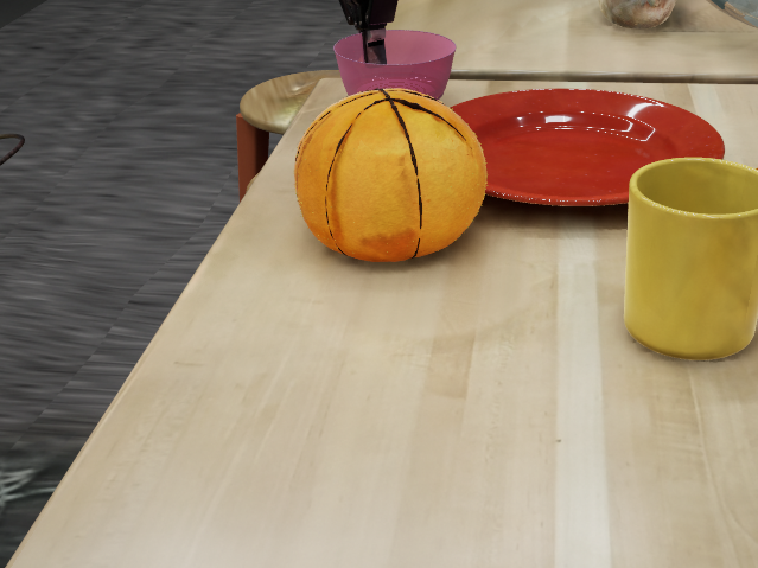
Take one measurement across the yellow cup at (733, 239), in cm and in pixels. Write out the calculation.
True size ≈ 12.0 cm
Endpoints: (729, 355), (737, 162)
Size in the image = √((737 − 729)² + (355 − 162)²) = 193 px
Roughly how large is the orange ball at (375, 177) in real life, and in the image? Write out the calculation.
True size ≈ 13.6 cm
Endpoints: (296, 195), (482, 153)
Size in the image = √((482 − 296)² + (195 − 153)²) = 191 px
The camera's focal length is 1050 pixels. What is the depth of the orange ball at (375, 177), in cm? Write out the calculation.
Depth = focal length × true size ÷ size in the image = 1050 × 13.6 ÷ 191 = 74.8 cm
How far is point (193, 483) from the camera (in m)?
0.551
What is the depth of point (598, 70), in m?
1.135
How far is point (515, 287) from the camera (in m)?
0.725
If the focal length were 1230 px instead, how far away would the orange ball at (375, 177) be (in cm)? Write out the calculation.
Depth = focal length × true size ÷ size in the image = 1230 × 13.6 ÷ 191 = 87.6 cm
